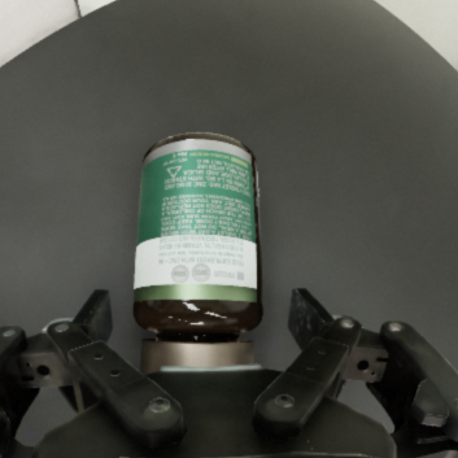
What is the fingertip distance to the point at column 24, row 40?
0.298 meters.
Is the point at column 391, row 64 less than 0.13 meters from where the fingers end?
No.
on the wrist cam picture how far up or down is the point at column 200, row 25 from where the fingers aim
0.198 meters up.
lateral offset of the point at column 200, row 25 from the gripper fingers?
0.006 meters to the right.
